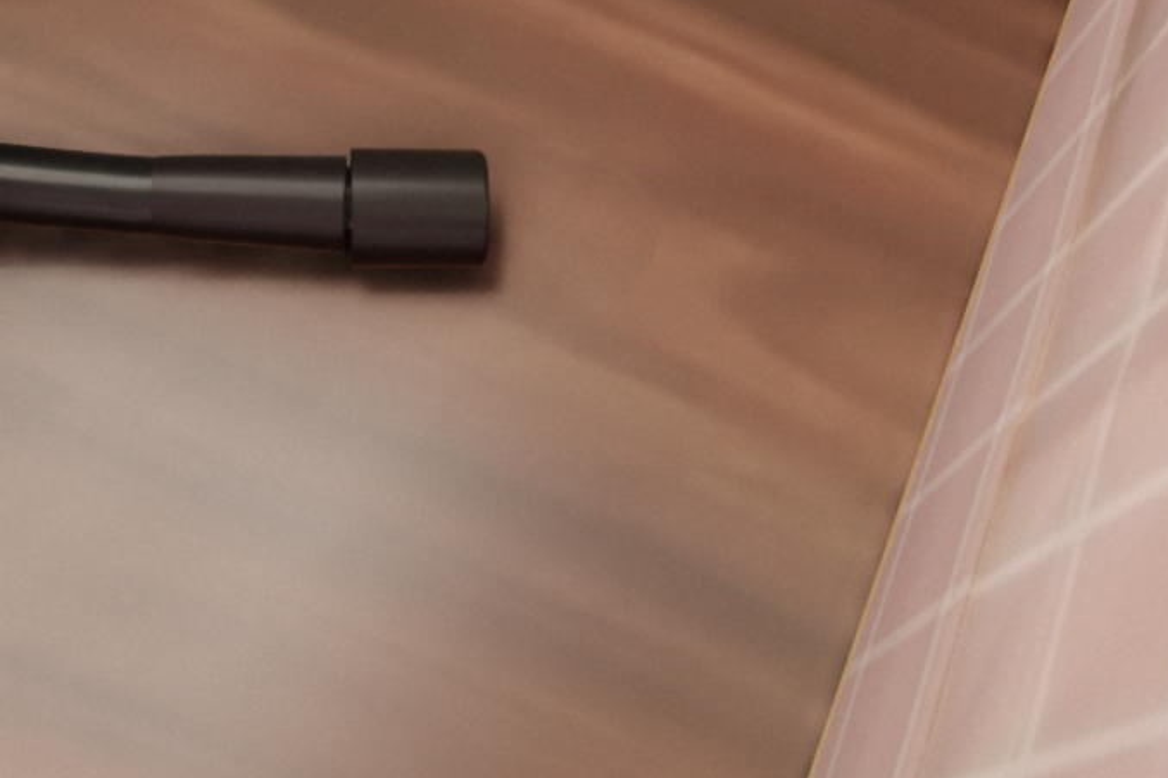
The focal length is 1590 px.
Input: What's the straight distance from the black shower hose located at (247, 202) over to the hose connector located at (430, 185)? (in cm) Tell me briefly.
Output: Roughly 3.3 centimetres in a straight line.
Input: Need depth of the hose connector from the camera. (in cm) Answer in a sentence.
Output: It's roughly 29.0 centimetres from the lens.
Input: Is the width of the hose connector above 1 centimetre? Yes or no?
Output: yes
